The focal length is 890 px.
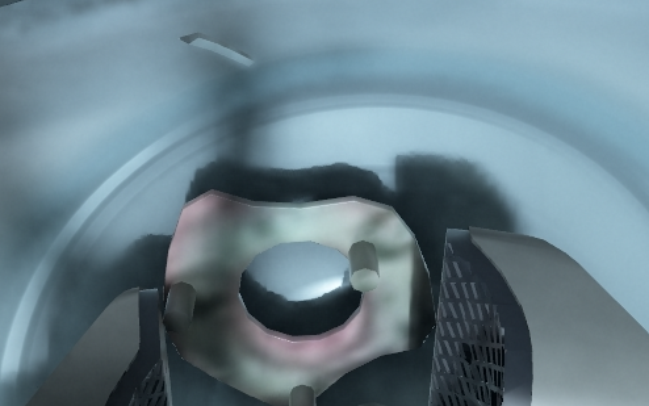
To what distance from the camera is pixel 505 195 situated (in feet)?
0.47

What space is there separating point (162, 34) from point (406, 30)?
0.128ft

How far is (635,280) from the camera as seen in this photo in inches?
5.78

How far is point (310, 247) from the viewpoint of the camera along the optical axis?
146mm

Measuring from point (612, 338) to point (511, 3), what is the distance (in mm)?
33

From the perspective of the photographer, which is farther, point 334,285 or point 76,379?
point 334,285

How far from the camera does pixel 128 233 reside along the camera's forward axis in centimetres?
14.4

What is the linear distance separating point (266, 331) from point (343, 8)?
6.5 centimetres

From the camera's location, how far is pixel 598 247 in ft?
0.48

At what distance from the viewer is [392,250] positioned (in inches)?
4.84

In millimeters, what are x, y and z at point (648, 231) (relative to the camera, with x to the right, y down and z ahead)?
(52, 5, 144)

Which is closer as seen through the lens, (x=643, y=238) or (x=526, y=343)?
(x=526, y=343)

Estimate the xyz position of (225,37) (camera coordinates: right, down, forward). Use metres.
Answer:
(-0.009, -0.016, 0.085)

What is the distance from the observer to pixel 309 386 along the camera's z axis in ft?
0.45

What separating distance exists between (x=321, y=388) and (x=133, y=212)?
41mm

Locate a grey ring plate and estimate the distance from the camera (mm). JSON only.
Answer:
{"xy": [402, 317], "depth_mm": 129}

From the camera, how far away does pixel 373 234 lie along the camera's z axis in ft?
0.40
